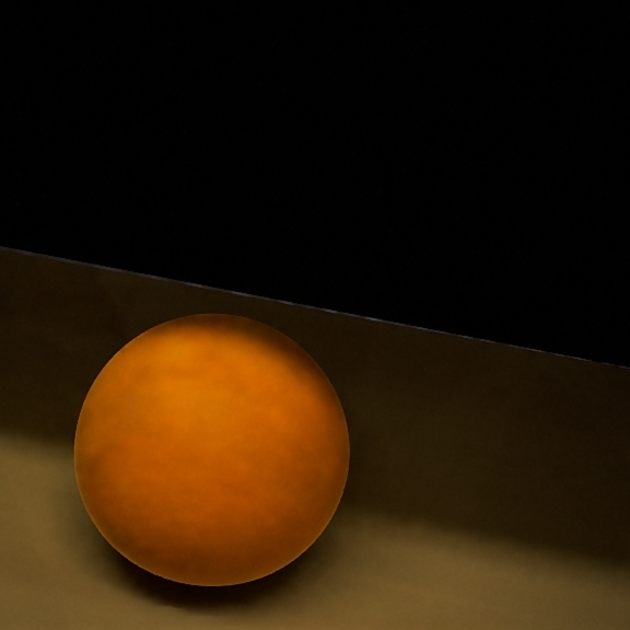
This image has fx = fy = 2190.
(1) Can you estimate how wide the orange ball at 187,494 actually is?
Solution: approximately 4.1 cm
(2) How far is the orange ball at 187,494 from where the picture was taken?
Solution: approximately 31.6 cm
